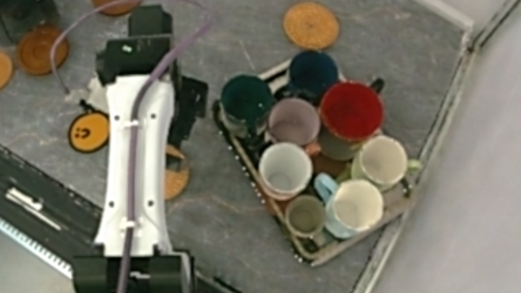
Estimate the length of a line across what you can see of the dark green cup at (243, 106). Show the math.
True size ≈ 10.8 cm
Edges: (235, 134), (254, 75)
Size in pixels = √((254 − 235)² + (134 − 75)²) = 62 px
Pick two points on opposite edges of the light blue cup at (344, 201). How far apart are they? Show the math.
True size ≈ 8.8 cm
Edges: (325, 207), (379, 193)
Size in pixels = √((379 − 325)² + (207 − 193)²) = 56 px
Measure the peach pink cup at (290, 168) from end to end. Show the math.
True size ≈ 8.8 cm
Edges: (290, 143), (290, 198)
Size in pixels = 198 − 143 = 55 px
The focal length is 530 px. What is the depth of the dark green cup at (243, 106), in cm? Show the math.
Distance = focal length × true size / size in pixels = 530 × 10.8 / 62 = 92.3 cm
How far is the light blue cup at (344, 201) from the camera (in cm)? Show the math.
Distance = focal length × true size / size in pixels = 530 × 8.8 / 56 = 83.3 cm
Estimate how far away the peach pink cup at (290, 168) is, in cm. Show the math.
Distance = focal length × true size / size in pixels = 530 × 8.8 / 55 = 84.8 cm
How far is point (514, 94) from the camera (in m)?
0.683
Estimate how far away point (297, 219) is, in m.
0.893
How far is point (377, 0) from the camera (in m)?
0.996
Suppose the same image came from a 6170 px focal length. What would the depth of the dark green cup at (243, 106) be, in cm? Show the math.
Distance = focal length × true size / size in pixels = 6170 × 10.8 / 62 = 1074.8 cm
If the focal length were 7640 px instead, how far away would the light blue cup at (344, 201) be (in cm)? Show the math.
Distance = focal length × true size / size in pixels = 7640 × 8.8 / 56 = 1200.6 cm
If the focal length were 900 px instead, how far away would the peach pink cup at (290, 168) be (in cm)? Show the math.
Distance = focal length × true size / size in pixels = 900 × 8.8 / 55 = 144.0 cm
